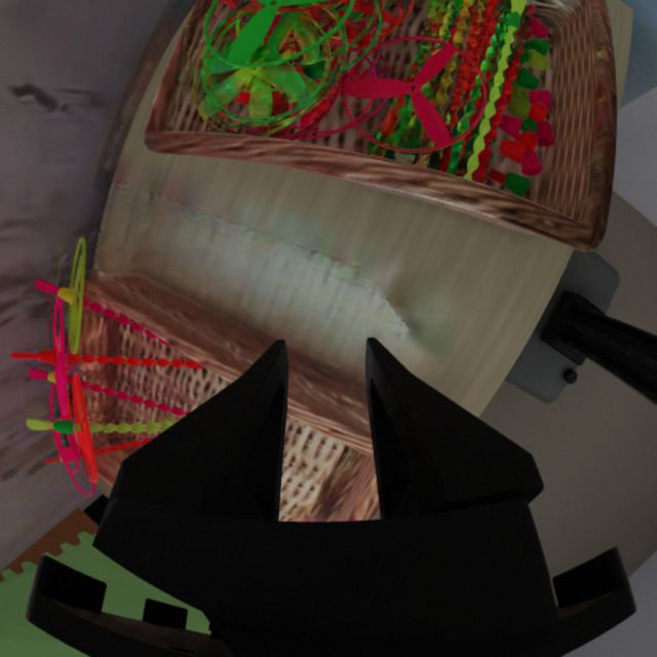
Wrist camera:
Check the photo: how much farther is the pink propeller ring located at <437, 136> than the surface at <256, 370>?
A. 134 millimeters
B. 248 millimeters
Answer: A
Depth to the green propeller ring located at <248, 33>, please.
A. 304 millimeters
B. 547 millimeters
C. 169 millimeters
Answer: C
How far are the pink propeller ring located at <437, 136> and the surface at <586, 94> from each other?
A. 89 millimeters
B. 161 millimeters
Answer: B
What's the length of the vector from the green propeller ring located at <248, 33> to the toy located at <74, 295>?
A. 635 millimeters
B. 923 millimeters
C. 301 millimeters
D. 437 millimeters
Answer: C
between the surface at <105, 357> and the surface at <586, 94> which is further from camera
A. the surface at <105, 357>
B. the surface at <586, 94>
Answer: A
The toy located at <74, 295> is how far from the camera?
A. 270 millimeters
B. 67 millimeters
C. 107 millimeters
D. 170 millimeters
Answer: A
